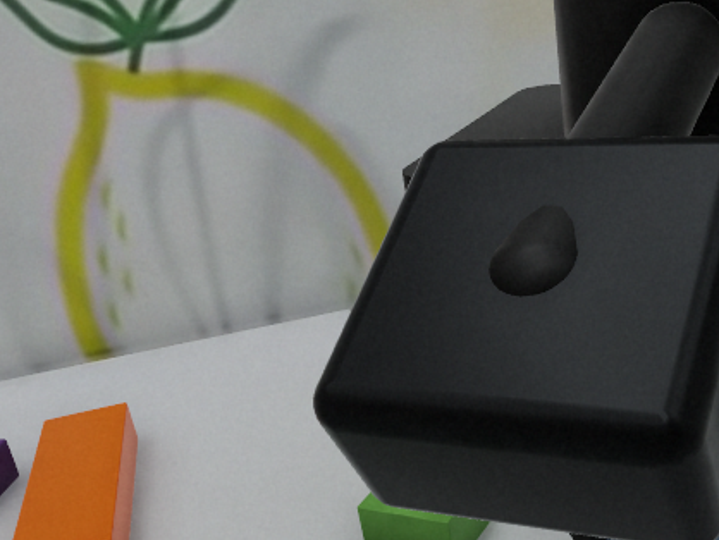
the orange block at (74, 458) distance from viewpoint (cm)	34
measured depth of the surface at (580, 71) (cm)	18
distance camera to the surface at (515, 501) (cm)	11
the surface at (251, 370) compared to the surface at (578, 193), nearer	surface at (578, 193)
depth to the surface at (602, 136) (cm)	13
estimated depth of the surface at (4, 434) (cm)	40
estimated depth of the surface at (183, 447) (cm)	37
